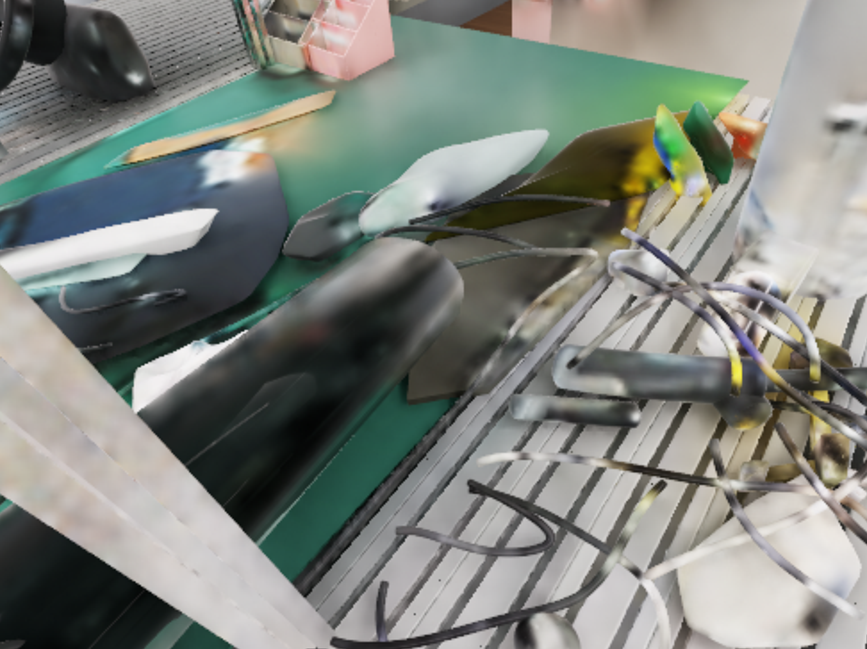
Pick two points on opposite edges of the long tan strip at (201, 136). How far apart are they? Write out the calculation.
True size ≈ 30.9 cm
Endpoints: (103, 165), (331, 99)
Apparent size = √((331 - 103)² + (165 - 99)²) = 237 px
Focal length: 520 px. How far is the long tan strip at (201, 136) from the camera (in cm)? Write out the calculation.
Distance from the camera = focal length × true size / apparent size = 520 × 30.9 / 237 = 67.8 cm
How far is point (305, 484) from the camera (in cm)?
30.6
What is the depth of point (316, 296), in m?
0.35
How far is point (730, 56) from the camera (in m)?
1.58
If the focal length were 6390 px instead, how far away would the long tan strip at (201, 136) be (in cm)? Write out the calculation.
Distance from the camera = focal length × true size / apparent size = 6390 × 30.9 / 237 = 833.1 cm
